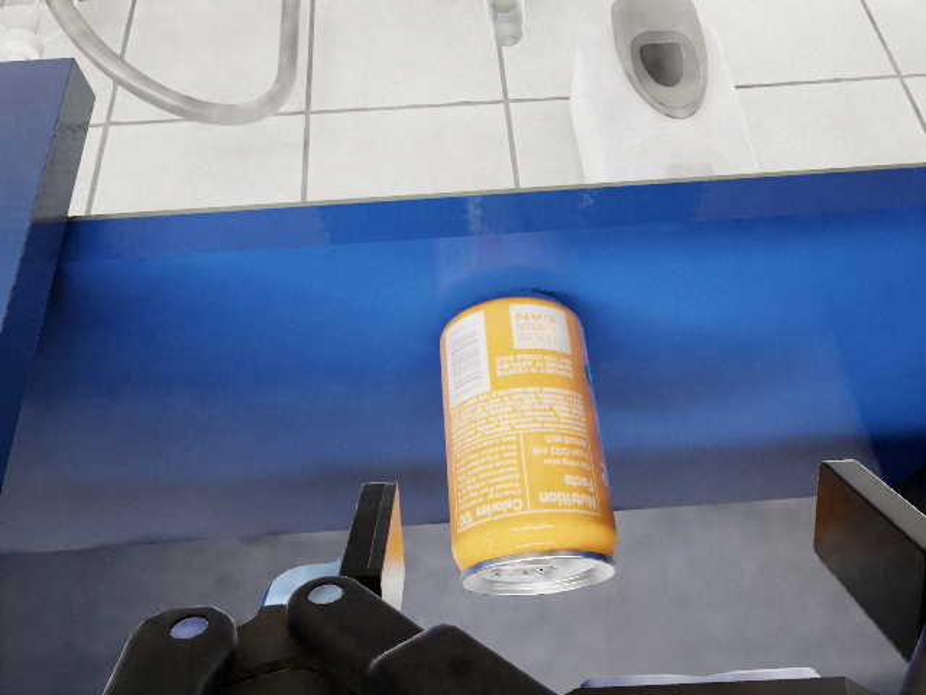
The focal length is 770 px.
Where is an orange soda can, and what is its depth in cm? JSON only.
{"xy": [531, 394], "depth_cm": 27.1}
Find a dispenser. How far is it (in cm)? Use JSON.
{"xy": [654, 35], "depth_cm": 67.0}
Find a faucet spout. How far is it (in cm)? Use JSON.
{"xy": [285, 76], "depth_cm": 69.1}
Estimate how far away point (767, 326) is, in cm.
33.7
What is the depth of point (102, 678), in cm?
50.9
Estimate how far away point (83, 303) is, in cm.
28.8
